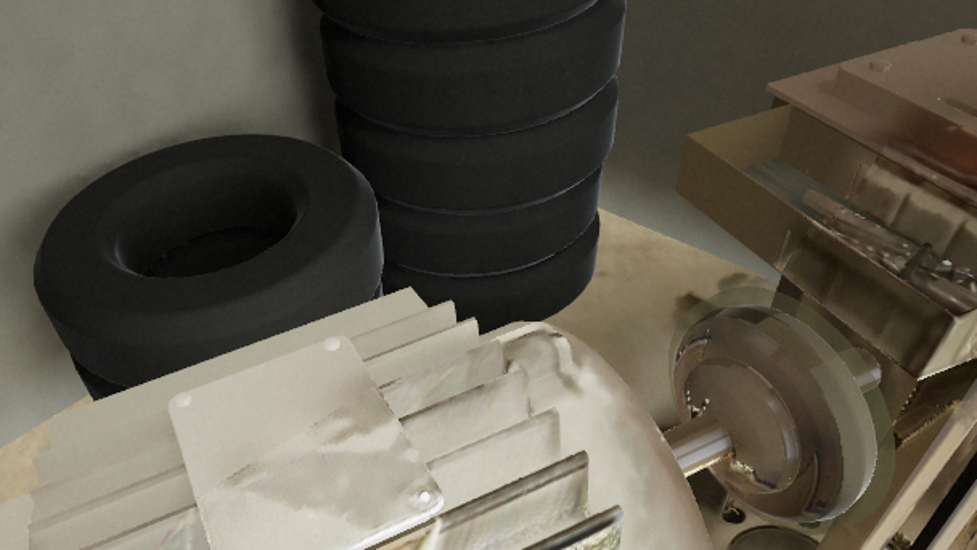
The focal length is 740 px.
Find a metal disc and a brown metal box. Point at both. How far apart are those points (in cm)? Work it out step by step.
Metal disc: at (731, 393), depth ≈ 28.9 cm
Brown metal box: at (964, 79), depth ≈ 73.3 cm
Difference in the image plane ≈ 51.7 cm
Depth difference = 73.3 − 28.9 = 44.4 cm
Straight-line distance = √(difference in the image plane² + depth difference²) = √(51.7² + 44.4²) = 68.1 cm
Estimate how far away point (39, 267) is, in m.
1.530
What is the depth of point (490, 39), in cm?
157.4
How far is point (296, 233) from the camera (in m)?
1.505
